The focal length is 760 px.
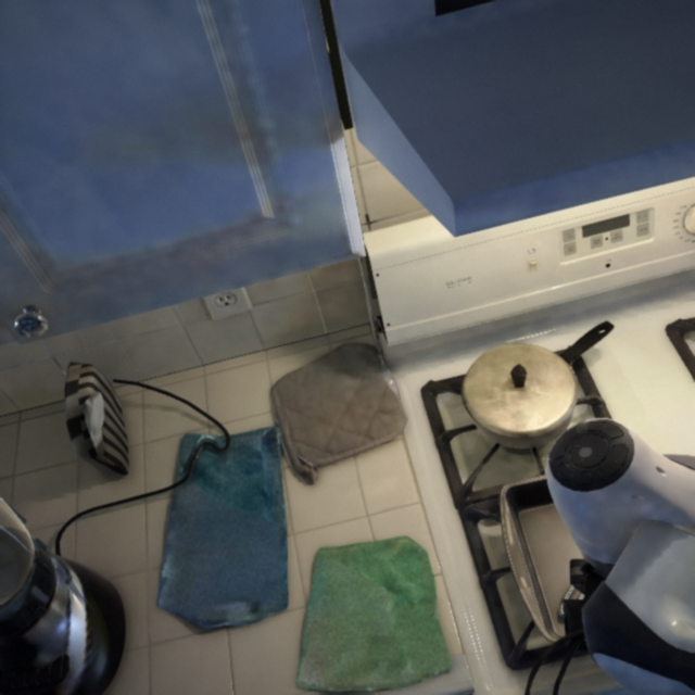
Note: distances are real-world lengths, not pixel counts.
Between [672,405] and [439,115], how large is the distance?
764 millimetres

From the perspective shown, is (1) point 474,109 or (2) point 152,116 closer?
(1) point 474,109

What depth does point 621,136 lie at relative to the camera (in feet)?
1.796

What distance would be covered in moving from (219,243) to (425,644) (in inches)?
22.87

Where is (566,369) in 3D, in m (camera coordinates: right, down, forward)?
(0.316, 0.032, 1.105)

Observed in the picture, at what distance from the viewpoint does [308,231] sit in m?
0.748

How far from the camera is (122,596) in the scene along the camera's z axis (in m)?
1.092

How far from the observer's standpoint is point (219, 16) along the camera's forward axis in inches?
22.65

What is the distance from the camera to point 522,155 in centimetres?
55.1

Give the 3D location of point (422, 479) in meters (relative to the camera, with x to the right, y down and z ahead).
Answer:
(0.113, 0.197, 1.140)

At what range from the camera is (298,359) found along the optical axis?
1.309 m

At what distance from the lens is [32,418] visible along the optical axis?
132.5cm

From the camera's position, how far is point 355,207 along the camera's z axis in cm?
74.2

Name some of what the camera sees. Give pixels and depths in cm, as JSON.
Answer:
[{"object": "metal lid", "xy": [525, 371], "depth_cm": 107.1}, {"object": "quilted pot holder", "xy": [340, 389], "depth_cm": 124.0}, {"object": "blue cloth", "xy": [244, 487], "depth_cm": 115.9}, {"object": "green cloth", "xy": [344, 645], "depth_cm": 99.2}, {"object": "stove grate", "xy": [470, 515], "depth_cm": 108.2}, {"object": "striped container", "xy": [97, 403], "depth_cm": 113.1}]

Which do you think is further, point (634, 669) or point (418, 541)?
point (418, 541)

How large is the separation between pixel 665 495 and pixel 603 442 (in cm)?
5.9

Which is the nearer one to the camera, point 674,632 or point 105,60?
point 674,632

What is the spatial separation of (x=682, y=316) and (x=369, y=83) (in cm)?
86.6
